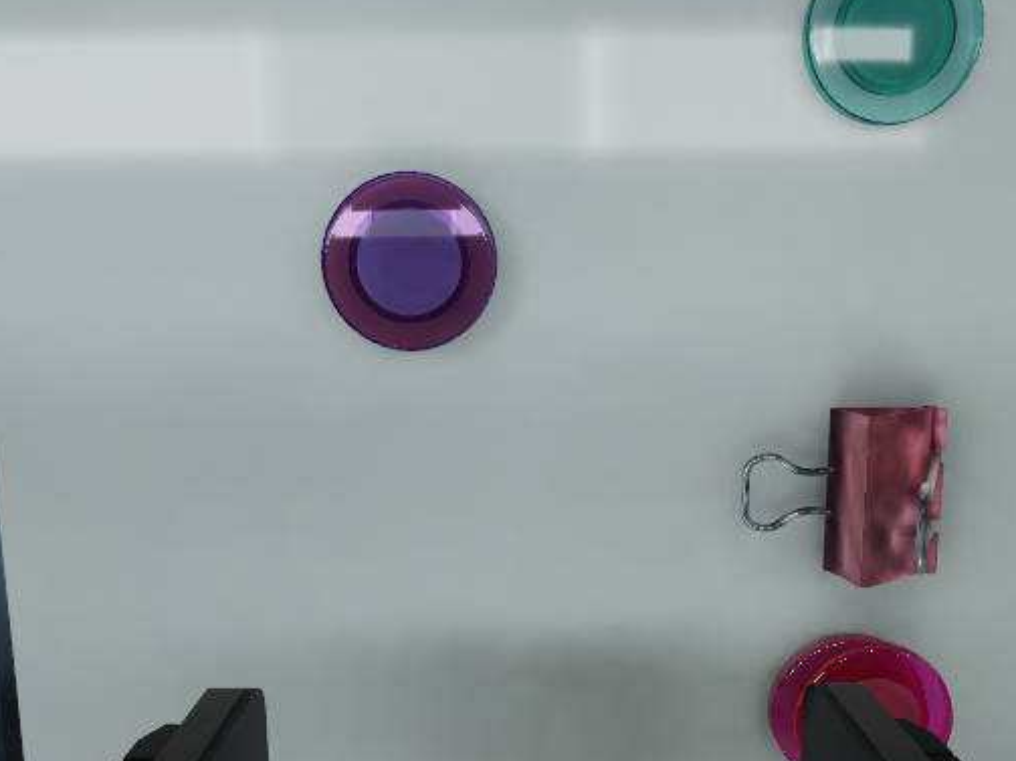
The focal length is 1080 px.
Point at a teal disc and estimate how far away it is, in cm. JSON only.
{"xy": [863, 53], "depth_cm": 18.4}
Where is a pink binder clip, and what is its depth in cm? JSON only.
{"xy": [879, 493], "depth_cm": 19.5}
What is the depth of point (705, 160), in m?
0.20
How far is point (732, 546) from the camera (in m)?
0.21
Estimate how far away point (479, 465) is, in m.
0.21
